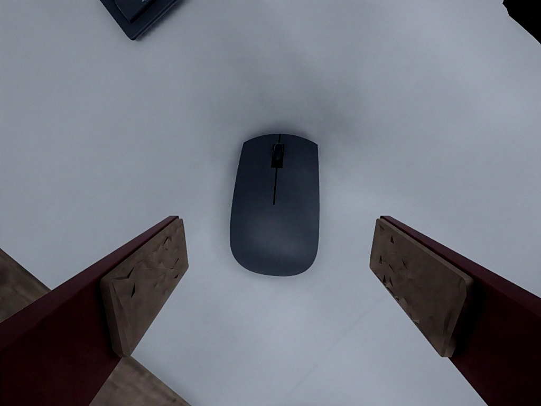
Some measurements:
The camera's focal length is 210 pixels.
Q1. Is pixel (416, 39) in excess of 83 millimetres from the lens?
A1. yes

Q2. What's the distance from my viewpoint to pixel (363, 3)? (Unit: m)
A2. around 0.157 metres

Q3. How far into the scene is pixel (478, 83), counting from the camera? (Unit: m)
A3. around 0.162 metres

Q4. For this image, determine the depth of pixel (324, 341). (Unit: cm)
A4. around 17.4 centimetres

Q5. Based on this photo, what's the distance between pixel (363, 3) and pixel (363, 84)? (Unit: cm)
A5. around 6.0 centimetres

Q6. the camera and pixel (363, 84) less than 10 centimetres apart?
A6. no

